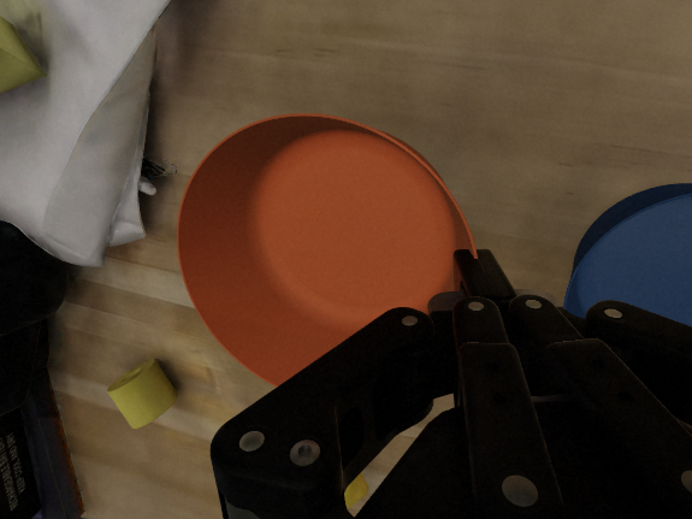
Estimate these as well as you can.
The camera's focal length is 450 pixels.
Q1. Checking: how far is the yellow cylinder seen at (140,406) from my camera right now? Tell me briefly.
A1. The yellow cylinder seen at (140,406) is at a depth of 36.4cm.

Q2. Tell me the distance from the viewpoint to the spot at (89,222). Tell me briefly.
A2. The depth of the spot at (89,222) is 30.6cm.

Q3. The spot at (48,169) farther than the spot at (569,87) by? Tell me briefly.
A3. The front-to-back separation from the spot at (569,87) back to the spot at (48,169) is 7.7cm.

